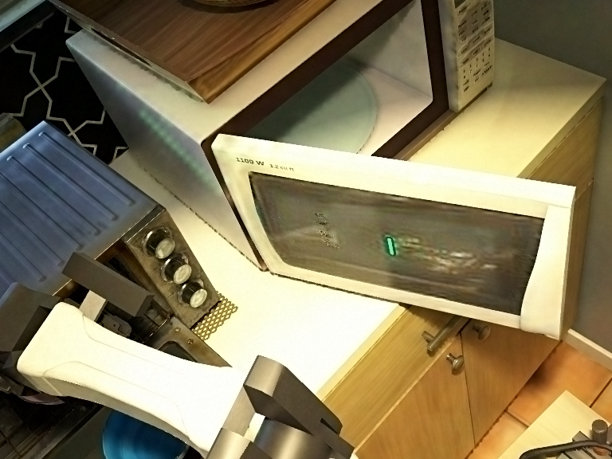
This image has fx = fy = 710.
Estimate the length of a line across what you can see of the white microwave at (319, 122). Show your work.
Physical size ≈ 38.9 cm
Opposite edges: (304, 280), (331, 4)
Size in the image = √((331 − 304)² + (280 − 4)²) = 277 px
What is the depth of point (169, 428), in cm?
54.1
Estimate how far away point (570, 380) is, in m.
1.849
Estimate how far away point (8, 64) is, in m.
1.134
